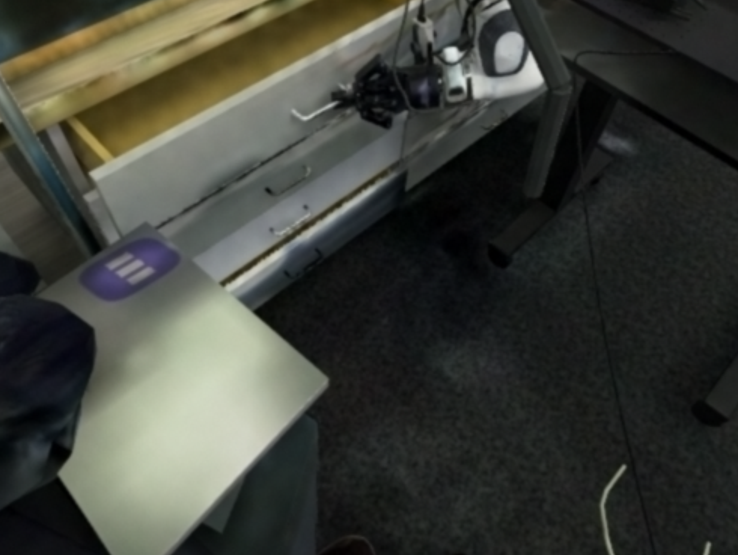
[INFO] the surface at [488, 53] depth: 0.906 m
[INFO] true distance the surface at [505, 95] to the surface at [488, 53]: 0.103 m
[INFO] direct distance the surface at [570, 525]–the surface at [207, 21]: 1.264 m
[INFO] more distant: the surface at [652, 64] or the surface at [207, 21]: The surface at [652, 64]
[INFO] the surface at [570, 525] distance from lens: 1.367 m
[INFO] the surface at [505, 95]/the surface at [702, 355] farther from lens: The surface at [702, 355]
